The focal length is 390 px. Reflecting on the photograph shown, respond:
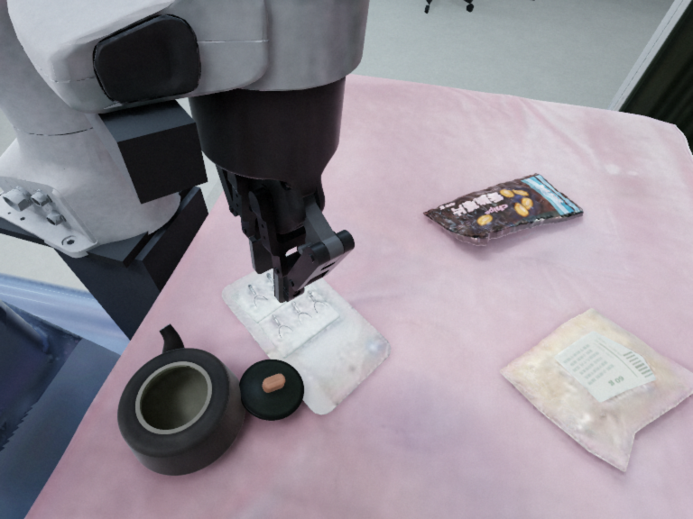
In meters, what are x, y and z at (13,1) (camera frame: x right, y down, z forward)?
(-0.108, -0.084, 0.125)

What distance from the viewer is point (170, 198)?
0.494m

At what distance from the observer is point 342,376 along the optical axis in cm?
38.1

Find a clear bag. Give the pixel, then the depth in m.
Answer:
(610,400), 0.364 m

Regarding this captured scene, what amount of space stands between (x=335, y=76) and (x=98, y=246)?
16.52 inches

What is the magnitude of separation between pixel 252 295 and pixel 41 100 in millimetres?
260

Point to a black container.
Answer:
(174, 422)

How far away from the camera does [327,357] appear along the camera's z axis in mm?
393

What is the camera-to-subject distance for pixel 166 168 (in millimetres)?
134

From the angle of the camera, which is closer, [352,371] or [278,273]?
[278,273]

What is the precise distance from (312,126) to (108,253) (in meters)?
0.384

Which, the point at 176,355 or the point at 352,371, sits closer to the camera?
the point at 176,355

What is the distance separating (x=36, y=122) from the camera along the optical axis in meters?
0.354

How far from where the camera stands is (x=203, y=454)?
11.96 inches

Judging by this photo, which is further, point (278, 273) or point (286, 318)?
point (286, 318)

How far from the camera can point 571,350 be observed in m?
0.383

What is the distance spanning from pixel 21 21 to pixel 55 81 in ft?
0.088

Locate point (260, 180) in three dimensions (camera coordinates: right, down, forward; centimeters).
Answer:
(-4.9, -4.5, 21.7)

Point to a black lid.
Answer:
[271, 386]

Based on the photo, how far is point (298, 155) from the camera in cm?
18.0
